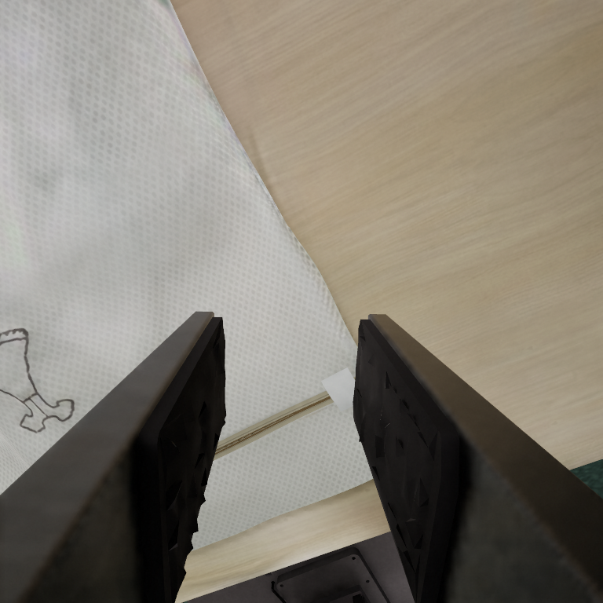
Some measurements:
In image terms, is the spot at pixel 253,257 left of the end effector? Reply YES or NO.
YES
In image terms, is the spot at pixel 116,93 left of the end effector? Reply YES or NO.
YES
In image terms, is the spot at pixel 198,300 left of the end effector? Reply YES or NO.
YES
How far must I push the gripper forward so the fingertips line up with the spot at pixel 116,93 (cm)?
About 15.9 centimeters along the axis.
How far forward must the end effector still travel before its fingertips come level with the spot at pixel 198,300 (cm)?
Around 17.8 centimeters to go.
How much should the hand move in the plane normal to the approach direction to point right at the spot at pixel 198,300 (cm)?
Shift 6.0 centimeters to the left and 2.7 centimeters down.
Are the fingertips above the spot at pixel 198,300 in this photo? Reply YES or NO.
NO.
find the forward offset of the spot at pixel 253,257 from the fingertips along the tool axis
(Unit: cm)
17.6 centimeters from the fingertips.
